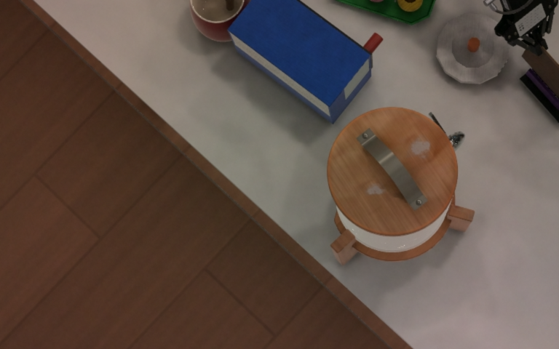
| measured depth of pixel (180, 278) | 2.5 m |
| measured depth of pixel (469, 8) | 1.8 m |
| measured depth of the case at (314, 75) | 1.6 m |
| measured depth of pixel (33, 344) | 2.5 m |
